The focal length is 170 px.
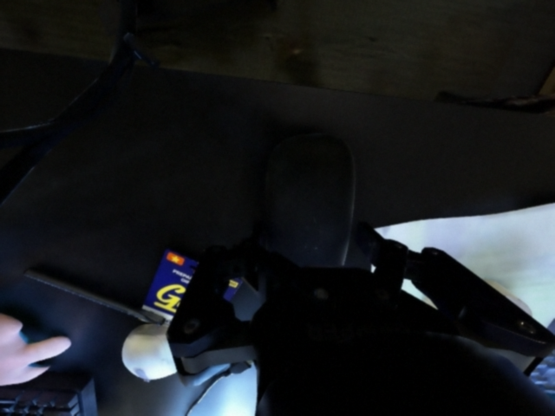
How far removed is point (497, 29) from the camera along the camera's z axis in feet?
2.283

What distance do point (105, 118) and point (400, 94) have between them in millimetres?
1032

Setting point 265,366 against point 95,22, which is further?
point 95,22

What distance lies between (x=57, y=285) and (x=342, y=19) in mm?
1085

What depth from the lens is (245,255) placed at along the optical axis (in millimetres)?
104

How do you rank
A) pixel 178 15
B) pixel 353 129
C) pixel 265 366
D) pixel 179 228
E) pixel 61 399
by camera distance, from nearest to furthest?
pixel 265 366 < pixel 353 129 < pixel 179 228 < pixel 61 399 < pixel 178 15

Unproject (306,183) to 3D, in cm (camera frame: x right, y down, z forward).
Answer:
(2.1, -1.8, 12.3)

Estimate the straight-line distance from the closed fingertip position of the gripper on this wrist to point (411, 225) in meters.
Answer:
0.118

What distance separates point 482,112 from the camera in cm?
15.0

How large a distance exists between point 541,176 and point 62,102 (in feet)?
1.459

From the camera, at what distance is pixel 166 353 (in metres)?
0.218

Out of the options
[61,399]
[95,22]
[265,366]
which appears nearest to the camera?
[265,366]

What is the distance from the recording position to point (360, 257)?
203 millimetres

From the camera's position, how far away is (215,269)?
9.0 cm

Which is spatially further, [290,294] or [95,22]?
[95,22]

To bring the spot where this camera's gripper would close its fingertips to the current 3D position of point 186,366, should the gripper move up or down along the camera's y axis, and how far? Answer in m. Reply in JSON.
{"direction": "down", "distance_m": 0.042}

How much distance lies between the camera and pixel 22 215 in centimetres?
17.6

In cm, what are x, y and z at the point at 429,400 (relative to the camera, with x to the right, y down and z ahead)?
(2.5, 3.1, 2.8)

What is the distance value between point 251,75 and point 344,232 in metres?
0.851

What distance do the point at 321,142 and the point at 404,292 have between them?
10.0 cm

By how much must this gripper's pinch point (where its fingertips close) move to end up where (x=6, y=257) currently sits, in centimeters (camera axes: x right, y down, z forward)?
(-33.4, 4.1, 2.2)

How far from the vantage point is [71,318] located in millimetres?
229

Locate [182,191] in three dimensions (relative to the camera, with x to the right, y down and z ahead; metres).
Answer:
(-0.094, -0.017, 0.170)

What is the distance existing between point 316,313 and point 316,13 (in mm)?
1007

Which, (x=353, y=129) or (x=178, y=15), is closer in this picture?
(x=353, y=129)

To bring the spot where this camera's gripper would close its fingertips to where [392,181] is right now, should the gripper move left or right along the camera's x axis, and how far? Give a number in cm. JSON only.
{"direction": "right", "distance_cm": 8.5}

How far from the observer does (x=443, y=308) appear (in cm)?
9.5
